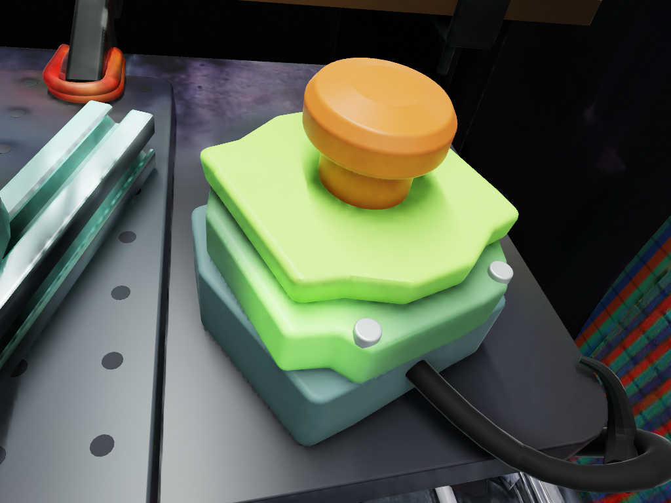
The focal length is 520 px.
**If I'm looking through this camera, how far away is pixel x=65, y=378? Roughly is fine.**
15 centimetres

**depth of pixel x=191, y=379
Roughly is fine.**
16 centimetres

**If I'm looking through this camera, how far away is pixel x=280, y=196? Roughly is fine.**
14 centimetres

